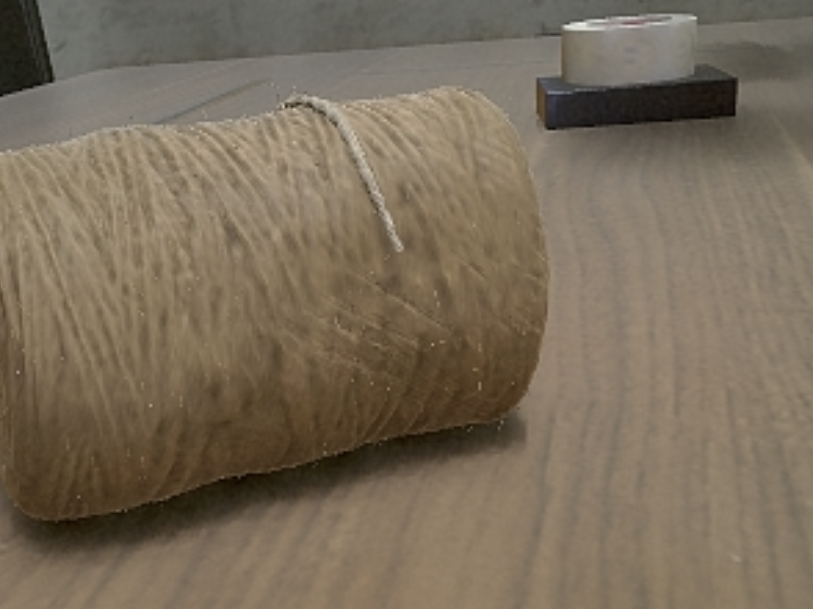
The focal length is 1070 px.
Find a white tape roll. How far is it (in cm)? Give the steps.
Position in the image: (640, 48)
Opposite edges: (561, 49), (693, 49)
Size in the image = 693 - 561 = 132 px
Real size ≈ 6.4 cm
Distance = focal length × real size / size in the image = 1070 × 6.4 / 132 = 51.9 cm
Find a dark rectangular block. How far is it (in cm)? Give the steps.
Position in the image: (557, 112)
Opposite edges: (536, 103), (737, 89)
Size in the image = √((737 - 536)² + (103 - 89)²) = 201 px
Real size ≈ 9.7 cm
Distance = focal length × real size / size in the image = 1070 × 9.7 / 201 = 51.6 cm
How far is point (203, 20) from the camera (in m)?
1.134
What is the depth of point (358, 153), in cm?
18.6
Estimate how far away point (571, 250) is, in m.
0.337
